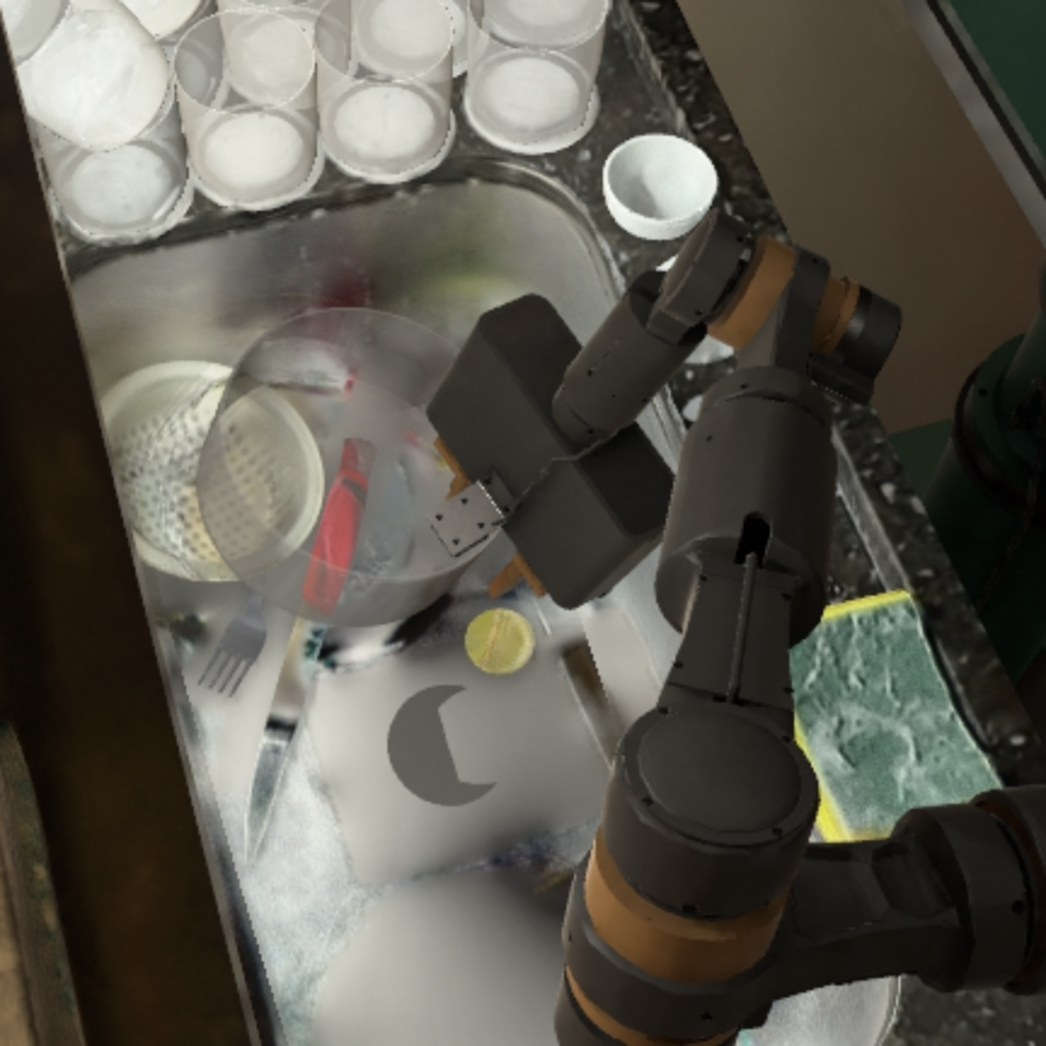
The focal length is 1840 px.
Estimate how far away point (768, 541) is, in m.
0.660
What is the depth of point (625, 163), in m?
1.064
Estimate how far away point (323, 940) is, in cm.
104.7
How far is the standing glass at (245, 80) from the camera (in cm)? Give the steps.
Physical size ≈ 11.4 cm
Endpoints: (236, 9), (264, 210)
Apparent size = √((264 − 236)² + (210 − 9)²) = 203 px
Depth = focal length × physical size / apparent size = 1840 × 11.4 / 203 = 103.3 cm
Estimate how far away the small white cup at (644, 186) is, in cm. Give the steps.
Physical size ≈ 6.4 cm
Endpoints: (603, 186), (716, 186)
Apparent size = 716 − 603 = 113 px
Depth = focal length × physical size / apparent size = 1840 × 6.4 / 113 = 104.2 cm
